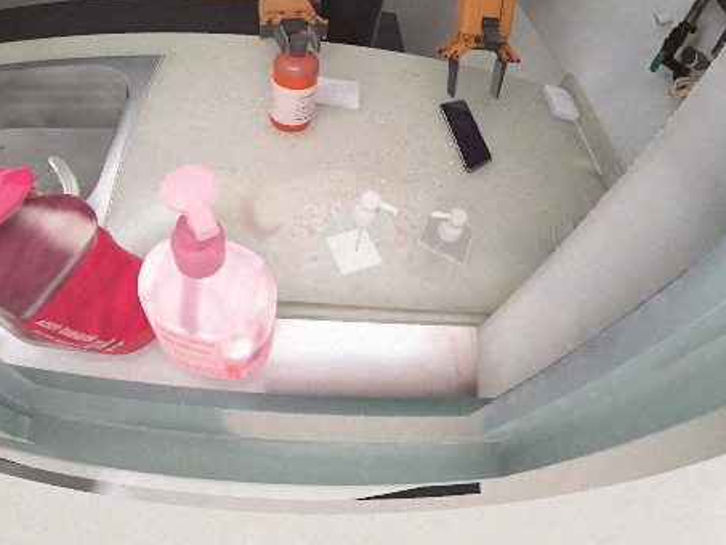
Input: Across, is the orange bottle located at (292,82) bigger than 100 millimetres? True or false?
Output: False
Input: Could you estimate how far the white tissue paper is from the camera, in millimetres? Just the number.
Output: 765
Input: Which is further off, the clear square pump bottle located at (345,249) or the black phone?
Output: black phone
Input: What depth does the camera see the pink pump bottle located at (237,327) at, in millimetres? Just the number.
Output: 327
